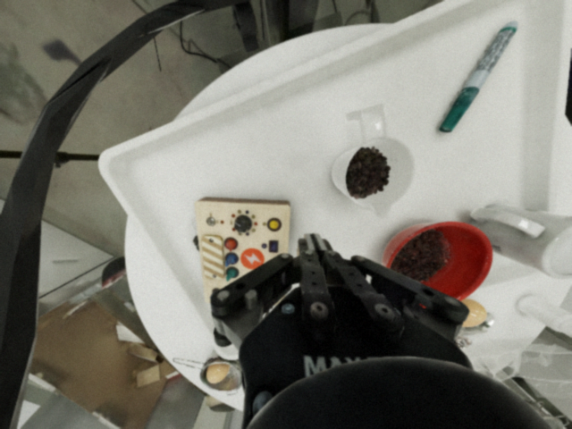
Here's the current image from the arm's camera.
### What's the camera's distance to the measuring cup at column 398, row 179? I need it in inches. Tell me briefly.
Around 8.6 inches.

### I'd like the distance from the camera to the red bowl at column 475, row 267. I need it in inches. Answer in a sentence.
It's about 10.8 inches away.

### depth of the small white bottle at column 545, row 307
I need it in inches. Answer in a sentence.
The small white bottle at column 545, row 307 sits about 12.7 inches away.

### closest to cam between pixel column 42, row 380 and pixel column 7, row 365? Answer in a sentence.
The closer one is pixel column 7, row 365.

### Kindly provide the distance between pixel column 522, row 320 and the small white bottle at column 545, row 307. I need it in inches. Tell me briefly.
3.2 inches or so.

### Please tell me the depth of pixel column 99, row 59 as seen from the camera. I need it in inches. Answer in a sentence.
The camera is 2.2 inches from pixel column 99, row 59.

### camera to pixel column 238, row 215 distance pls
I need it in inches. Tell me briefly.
About 10.5 inches.

